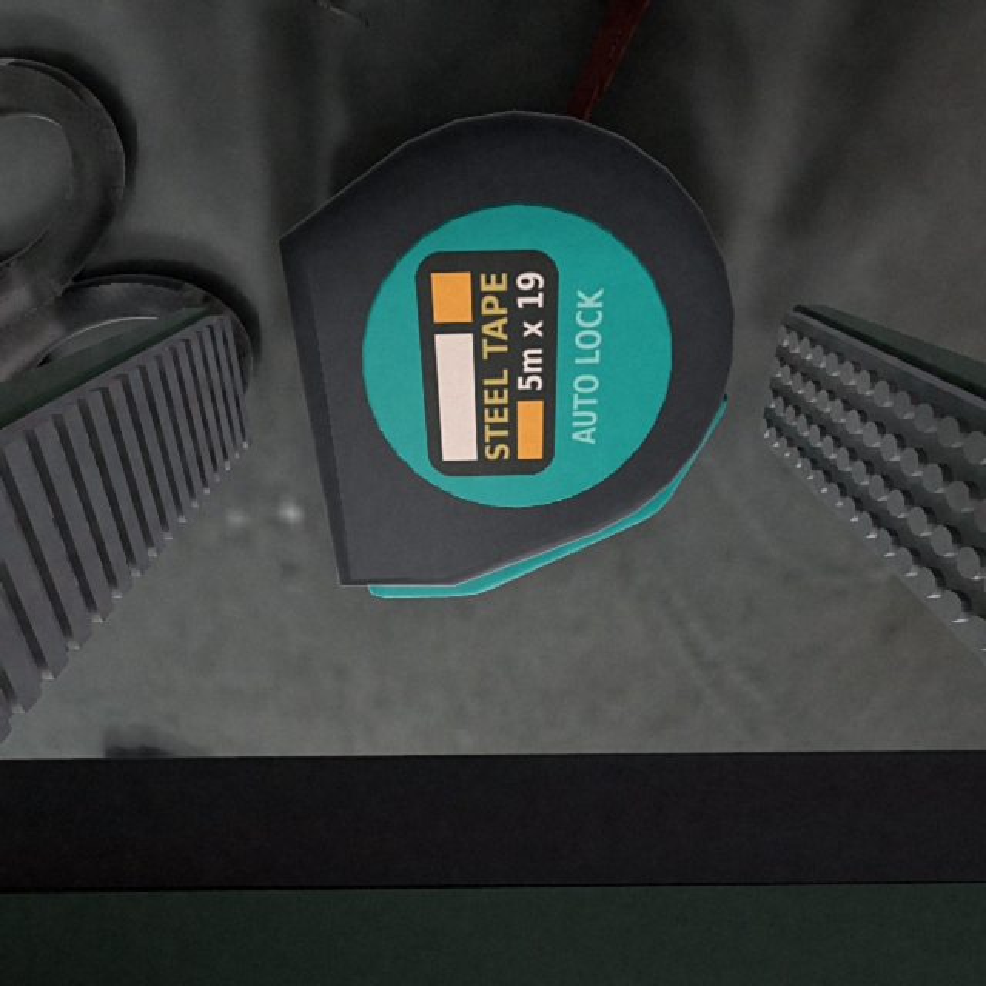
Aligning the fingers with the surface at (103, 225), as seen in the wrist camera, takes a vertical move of 2.2 cm up.
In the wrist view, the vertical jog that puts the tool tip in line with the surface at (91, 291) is 1.0 cm up.
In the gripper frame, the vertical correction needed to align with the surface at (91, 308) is 0.7 cm up.
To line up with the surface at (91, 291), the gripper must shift left.
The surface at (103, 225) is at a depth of 11.7 cm.
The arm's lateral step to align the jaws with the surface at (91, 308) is 7.8 cm left.
